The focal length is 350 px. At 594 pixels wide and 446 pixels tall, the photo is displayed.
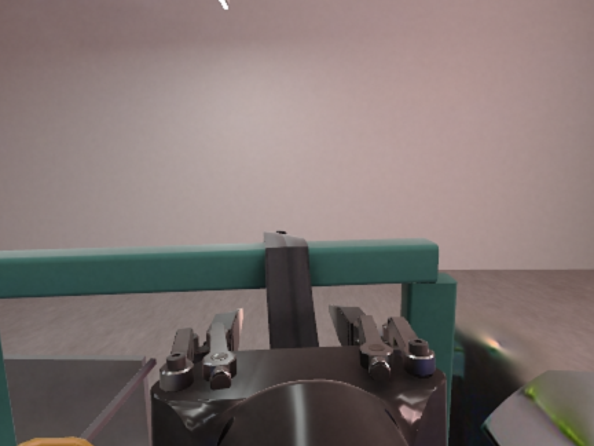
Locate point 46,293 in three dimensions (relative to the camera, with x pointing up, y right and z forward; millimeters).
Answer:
(-50, -176, 243)

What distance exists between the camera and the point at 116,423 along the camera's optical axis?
2.177 feet

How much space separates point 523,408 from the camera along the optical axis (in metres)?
0.91

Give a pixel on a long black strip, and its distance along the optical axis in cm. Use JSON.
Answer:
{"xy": [293, 281], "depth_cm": 24.0}

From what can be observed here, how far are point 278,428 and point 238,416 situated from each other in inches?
0.69

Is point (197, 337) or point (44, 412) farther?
point (44, 412)

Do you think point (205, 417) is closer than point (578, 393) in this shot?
Yes

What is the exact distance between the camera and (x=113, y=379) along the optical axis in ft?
2.13

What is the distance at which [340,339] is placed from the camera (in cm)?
19.2

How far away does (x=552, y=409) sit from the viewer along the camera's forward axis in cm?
90.3

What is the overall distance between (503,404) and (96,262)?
1.06 meters

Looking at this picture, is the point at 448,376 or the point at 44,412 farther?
the point at 44,412

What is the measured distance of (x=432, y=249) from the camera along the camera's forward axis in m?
0.26

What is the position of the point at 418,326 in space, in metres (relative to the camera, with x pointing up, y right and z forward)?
(-0.081, 0.094, 0.272)

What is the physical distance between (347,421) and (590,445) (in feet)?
3.60

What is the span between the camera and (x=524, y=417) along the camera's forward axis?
87.1 cm

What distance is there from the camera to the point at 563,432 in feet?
2.73

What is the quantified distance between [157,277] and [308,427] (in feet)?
0.68
